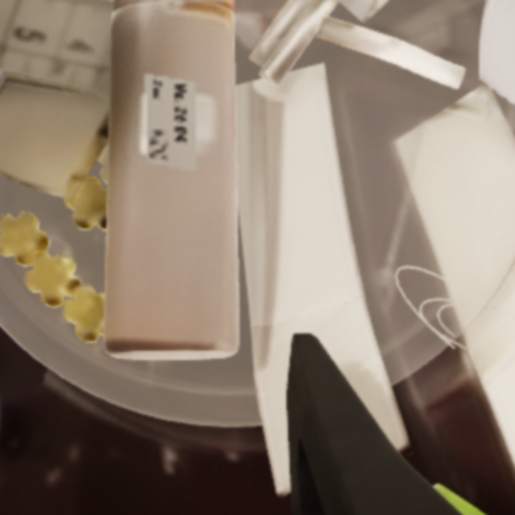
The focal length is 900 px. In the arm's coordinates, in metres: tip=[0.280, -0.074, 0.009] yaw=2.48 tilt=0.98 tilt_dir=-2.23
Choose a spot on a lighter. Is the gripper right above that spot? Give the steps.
Lighter: pixel (157, 110)
Where the gripper would land: (150, 390)
Gap right in the image ≈ 0.001 m
Gap up in the image ≈ 0.049 m
Image right, in the arm's axes = (cos(yaw), sin(yaw)) = (cos(2.48), sin(2.48)) = (-0.789, 0.614)
Image up, in the arm's axes = (-sin(yaw), cos(yaw)) = (-0.614, -0.789)
Move = gap right · image right + gap up · image up = 0.001 · (-0.789, 0.614) + 0.049 · (-0.614, -0.789) = (-0.031, -0.038) m
New position = tip + move = (0.280, -0.074) + (-0.031, -0.038) = (0.249, -0.112) m
Length of the move = √((-0.031)² + (-0.038)²) = 0.049 m
Lined up (within 0.02 m)? 0.049 ≥ 0.02, so no
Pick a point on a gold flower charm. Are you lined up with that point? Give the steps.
Gold flower charm: pixel (46, 277)
Where the gripper would land: (150, 390)
Gap right in the image ≈ -0.020 m
Gap up in the image ≈ 0.021 m
Image right, in the arm's axes = (cos(yaw), sin(yaw)) = (cos(2.48), sin(2.48)) = (-0.789, 0.614)
Image up, in the arm's axes = (-sin(yaw), cos(yaw)) = (-0.614, -0.789)
Move = gap right · image right + gap up · image up = -0.020 · (-0.789, 0.614) + 0.021 · (-0.614, -0.789) = (0.003, -0.029) m
New position = tip + move = (0.280, -0.074) + (0.003, -0.029) = (0.283, -0.103) m
Length of the move = √(0.003² + (-0.029)²) = 0.029 m
Lined up (within 0.02 m)? 0.029 ≥ 0.02, so no
